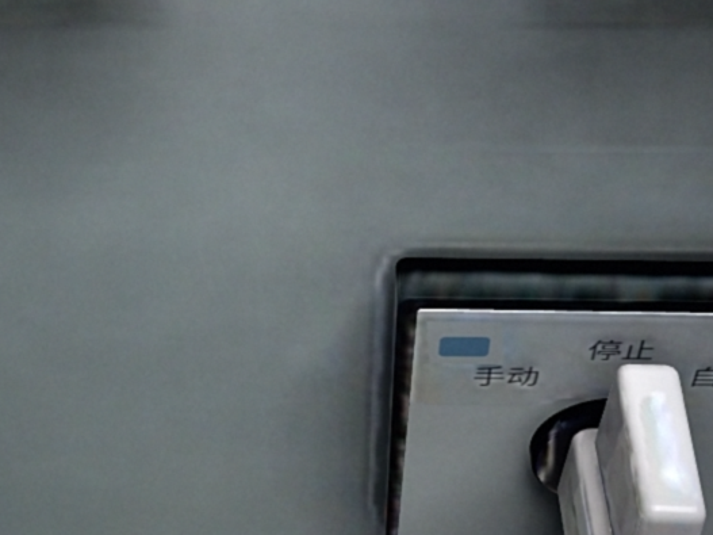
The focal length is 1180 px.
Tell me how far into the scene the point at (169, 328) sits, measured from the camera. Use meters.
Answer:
The camera is 0.135 meters from the point at (169, 328).
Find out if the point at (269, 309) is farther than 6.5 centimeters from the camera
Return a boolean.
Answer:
True
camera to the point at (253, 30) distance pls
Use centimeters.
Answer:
The depth is 10.6 centimeters.
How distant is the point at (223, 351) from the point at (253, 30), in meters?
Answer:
About 0.045 meters.
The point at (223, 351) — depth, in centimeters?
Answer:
It's about 13.8 centimeters away.
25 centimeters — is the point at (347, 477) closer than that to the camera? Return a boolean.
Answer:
True
